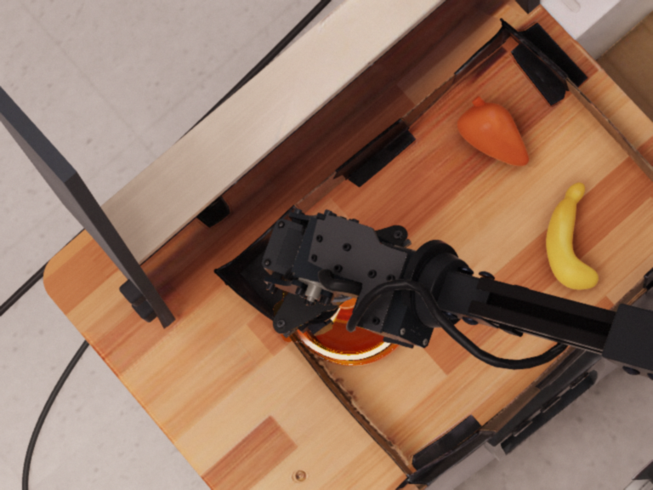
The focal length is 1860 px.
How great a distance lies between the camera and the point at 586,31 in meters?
1.286

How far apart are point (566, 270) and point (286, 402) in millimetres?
209

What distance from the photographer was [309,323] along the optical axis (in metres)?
1.147

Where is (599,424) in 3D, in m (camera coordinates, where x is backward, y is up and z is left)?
(-1.760, -0.170, -0.259)

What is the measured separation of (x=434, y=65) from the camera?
129.2 centimetres

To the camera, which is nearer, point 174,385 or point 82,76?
point 174,385

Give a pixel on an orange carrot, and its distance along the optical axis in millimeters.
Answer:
(479,128), 1247 millimeters

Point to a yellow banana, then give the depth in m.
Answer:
(558, 235), 1.244 m

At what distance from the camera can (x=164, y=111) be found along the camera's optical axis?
1.861 metres

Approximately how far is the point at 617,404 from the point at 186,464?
1.370 ft

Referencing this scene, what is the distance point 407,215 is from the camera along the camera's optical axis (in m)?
1.275

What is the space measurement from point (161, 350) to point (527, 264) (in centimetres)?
25.8

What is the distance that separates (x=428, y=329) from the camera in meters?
0.990

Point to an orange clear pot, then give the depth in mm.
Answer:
[365,361], 1221 mm

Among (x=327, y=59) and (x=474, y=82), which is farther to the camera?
(x=474, y=82)

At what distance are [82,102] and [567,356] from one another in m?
0.790

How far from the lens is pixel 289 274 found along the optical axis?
1.057m

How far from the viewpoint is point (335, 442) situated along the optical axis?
125.3 cm

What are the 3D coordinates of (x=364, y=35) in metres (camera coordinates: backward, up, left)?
(-1.167, 0.132, -0.024)
